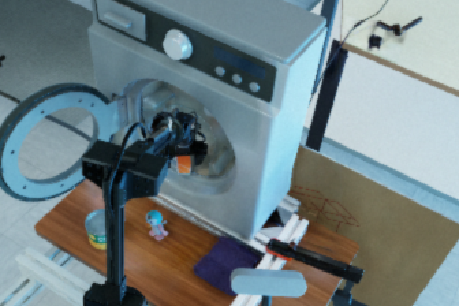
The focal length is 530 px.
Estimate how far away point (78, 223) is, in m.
1.14
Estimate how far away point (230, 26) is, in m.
0.82
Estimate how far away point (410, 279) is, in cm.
123.4
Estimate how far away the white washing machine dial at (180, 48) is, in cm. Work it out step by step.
True size ≈ 5.0 cm
Opposite edges: (166, 34), (188, 56)
Size in the image = √((188 - 166)² + (56 - 34)²) = 31 px
Depth = focal length × true size / size in the image = 530 × 5.0 / 31 = 85.5 cm
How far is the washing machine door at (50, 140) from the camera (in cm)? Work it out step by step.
True size ≈ 24.5 cm
Opposite edges: (11, 196), (89, 86)
Size in the image = √((89 - 11)² + (196 - 86)²) = 135 px
Depth = focal length × true size / size in the image = 530 × 24.5 / 135 = 96.2 cm
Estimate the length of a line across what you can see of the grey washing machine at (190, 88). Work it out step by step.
True size ≈ 41.5 cm
Opposite edges: (90, 47), (301, 134)
Size in the image = √((301 - 90)² + (134 - 47)²) = 228 px
